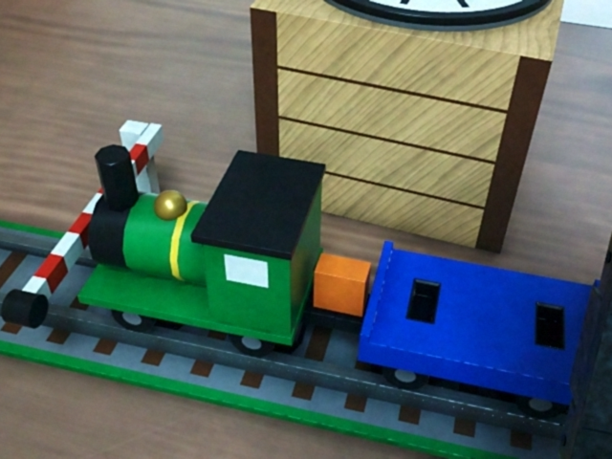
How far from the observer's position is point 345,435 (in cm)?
30.4

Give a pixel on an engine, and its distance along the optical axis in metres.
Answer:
[178, 256], 0.292 metres

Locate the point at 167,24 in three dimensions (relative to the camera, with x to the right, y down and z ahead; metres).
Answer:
(-0.114, -0.170, 0.587)

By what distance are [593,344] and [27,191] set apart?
0.360m

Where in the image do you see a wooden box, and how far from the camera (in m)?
[424,129], 0.351 m

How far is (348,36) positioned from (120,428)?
206mm

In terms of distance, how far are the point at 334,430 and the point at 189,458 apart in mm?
62

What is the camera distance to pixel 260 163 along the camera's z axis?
11.65 inches

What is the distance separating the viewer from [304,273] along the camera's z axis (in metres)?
0.298

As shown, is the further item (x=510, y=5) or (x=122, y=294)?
(x=510, y=5)

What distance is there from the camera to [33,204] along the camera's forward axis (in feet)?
1.365

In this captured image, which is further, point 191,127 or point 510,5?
point 191,127

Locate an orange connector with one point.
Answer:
(350, 284)

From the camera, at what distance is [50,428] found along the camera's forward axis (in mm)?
306

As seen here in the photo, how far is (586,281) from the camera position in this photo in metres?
0.373

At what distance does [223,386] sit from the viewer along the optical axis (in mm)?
316

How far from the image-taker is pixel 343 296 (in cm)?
29.8

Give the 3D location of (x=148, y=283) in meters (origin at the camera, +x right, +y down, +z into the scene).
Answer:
(-0.069, 0.024, 0.312)

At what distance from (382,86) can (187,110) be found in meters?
0.190

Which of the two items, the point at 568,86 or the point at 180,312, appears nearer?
the point at 180,312
